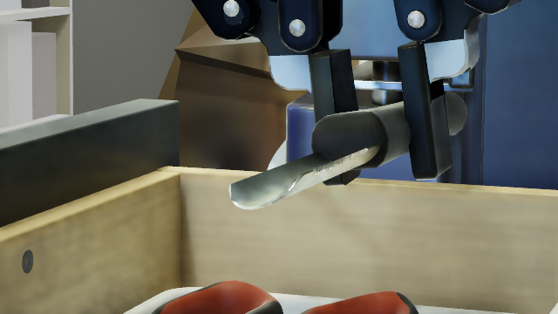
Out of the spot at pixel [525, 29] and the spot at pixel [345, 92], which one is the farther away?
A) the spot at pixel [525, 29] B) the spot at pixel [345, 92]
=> A
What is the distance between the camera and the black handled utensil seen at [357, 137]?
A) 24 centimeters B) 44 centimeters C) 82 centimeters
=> B
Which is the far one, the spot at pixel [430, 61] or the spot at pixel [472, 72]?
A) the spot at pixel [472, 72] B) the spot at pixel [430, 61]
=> A
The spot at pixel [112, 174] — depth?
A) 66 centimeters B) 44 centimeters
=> A
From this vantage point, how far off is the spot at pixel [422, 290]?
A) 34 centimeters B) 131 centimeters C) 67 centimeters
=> C
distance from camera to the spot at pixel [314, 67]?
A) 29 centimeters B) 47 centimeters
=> B
